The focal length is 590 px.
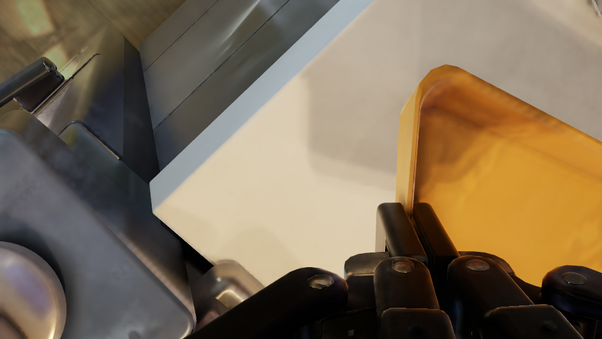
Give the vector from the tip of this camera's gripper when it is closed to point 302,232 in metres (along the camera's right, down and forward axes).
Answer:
(-0.028, 0.009, 0.096)

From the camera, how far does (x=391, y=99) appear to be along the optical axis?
0.261 metres

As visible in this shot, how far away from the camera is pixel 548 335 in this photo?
0.095m

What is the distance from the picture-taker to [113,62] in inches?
24.97

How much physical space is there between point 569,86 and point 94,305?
235mm

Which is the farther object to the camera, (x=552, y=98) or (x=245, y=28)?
(x=245, y=28)

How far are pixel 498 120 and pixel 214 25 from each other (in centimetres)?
48.1

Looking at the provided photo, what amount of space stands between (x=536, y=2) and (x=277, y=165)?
0.453ft

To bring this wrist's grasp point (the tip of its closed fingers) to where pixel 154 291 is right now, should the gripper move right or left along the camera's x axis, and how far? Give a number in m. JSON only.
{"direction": "left", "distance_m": 0.086}

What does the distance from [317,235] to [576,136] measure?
0.428 feet

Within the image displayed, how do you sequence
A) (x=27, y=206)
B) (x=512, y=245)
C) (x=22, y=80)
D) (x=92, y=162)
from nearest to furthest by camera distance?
1. (x=512, y=245)
2. (x=27, y=206)
3. (x=92, y=162)
4. (x=22, y=80)

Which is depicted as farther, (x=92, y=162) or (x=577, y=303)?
(x=92, y=162)

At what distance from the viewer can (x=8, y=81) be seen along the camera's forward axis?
2.068 feet

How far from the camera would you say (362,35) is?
248 mm

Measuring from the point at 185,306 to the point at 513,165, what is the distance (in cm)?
13.2

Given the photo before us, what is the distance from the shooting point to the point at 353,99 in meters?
0.256

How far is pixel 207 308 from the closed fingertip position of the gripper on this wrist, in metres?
0.103

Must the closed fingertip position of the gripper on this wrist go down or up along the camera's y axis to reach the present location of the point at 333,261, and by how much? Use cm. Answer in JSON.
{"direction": "down", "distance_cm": 2.4}

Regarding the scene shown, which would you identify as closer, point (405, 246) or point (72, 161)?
point (405, 246)

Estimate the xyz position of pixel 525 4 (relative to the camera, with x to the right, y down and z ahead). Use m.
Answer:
(0.101, -0.074, 0.265)

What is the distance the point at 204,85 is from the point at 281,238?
20.2 cm

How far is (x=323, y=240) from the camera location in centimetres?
27.2

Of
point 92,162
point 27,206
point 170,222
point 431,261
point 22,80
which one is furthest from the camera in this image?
point 22,80

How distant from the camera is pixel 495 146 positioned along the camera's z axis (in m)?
0.179

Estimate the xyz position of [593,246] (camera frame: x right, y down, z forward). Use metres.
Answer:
(0.102, 0.027, 0.206)

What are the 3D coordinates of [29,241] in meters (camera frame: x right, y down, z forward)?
(-0.104, 0.028, 0.225)

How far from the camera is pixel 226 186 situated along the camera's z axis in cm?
25.2
